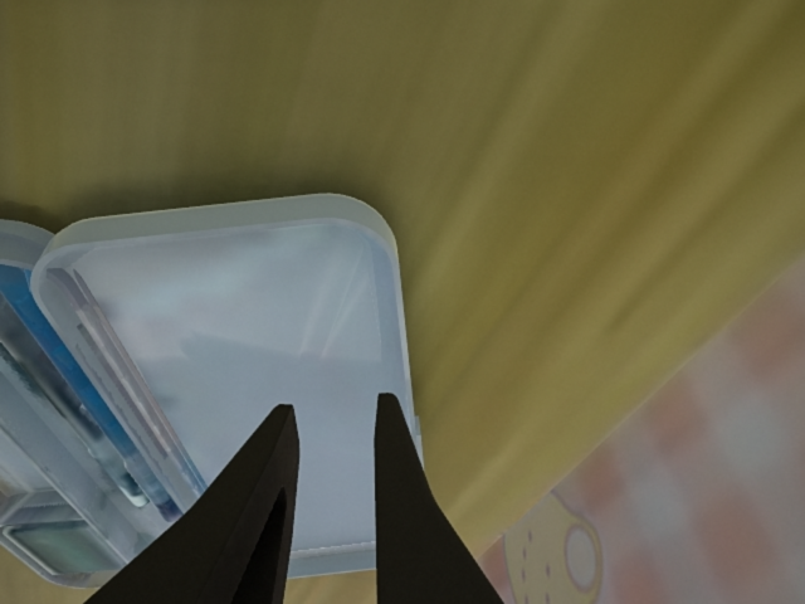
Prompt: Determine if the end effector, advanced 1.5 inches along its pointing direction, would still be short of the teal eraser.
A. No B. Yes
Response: B. Yes

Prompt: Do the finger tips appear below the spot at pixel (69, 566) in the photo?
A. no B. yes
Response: A. no

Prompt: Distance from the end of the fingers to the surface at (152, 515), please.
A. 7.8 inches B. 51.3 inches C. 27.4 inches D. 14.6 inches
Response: A. 7.8 inches

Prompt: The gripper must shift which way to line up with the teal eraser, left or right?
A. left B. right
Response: A. left

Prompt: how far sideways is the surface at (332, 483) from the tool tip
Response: 0.7 inches to the left

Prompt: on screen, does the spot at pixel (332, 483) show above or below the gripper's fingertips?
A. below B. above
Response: A. below

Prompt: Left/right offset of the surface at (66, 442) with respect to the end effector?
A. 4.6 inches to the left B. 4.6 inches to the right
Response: A. 4.6 inches to the left

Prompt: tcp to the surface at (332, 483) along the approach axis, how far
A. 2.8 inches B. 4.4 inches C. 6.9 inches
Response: A. 2.8 inches

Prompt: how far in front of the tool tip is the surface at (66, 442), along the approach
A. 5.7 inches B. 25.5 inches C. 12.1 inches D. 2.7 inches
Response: D. 2.7 inches

